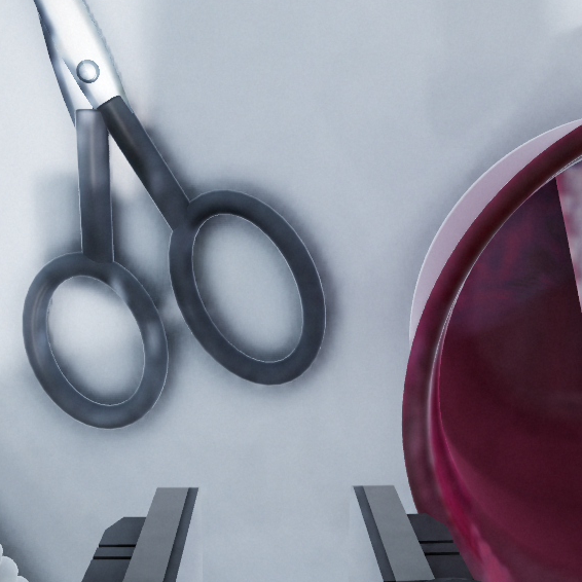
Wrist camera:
Question: What is the depth value of the spot at 426,414?
A. 0.187 m B. 0.119 m C. 0.463 m D. 0.294 m
Answer: A.

Question: What is the depth value of the scissors @ 91,110?
A. 0.171 m B. 0.119 m C. 0.244 m
Answer: C.

Question: What is the depth value of the spot at 326,161?
A. 0.053 m B. 0.117 m C. 0.256 m D. 0.024 m
Answer: C.

Question: What is the depth value of the spot at 513,369?
A. 0.273 m B. 1.056 m C. 0.537 m D. 0.139 m
Answer: A.

Question: What is the depth value of the spot at 444,478?
A. 0.344 m B. 0.583 m C. 0.203 m
Answer: C.

Question: What is the depth value of the spot at 51,427?
A. 0.162 m B. 0.272 m
Answer: B.

